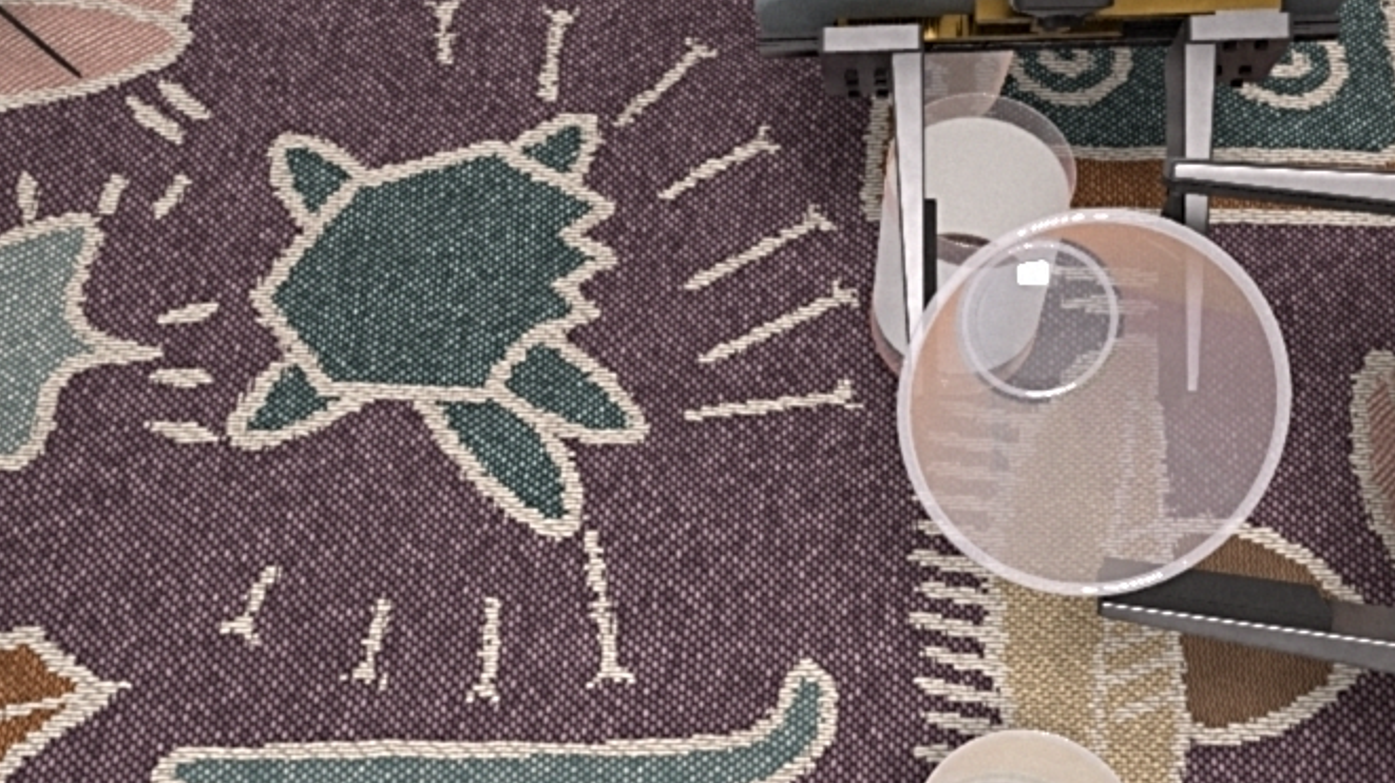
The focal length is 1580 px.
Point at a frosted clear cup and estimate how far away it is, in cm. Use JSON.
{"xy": [1060, 370], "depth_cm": 46.2}
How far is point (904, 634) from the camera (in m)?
0.537
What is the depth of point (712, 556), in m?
0.547
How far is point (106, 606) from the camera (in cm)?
53.2
